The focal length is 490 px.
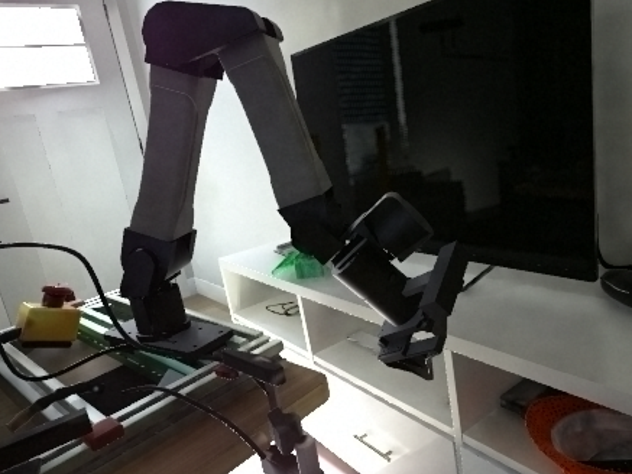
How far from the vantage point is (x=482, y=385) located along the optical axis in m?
0.923

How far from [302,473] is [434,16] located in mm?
945

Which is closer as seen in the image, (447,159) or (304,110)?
(447,159)

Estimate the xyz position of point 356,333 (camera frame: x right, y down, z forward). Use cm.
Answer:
(12.0, 28.0, 141.6)

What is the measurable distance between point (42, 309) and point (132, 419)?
0.348 metres

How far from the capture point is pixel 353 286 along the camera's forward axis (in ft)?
1.882

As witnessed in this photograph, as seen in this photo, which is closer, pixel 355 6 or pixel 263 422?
pixel 263 422

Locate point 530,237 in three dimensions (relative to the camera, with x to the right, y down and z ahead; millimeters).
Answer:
(436, 2, 966)

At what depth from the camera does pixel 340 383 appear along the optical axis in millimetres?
1251

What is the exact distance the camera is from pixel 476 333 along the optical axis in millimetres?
843

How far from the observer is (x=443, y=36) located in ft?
3.397

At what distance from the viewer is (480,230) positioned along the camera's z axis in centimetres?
106.9

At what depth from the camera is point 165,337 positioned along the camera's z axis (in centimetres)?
64.1

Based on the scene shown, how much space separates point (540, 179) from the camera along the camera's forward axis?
0.919 meters

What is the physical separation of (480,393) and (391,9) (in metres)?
1.102

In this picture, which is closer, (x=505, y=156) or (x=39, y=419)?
(x=39, y=419)

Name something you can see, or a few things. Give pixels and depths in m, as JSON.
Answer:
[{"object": "black glasses case", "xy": [628, 285], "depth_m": 0.808}]

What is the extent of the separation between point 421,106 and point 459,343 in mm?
571
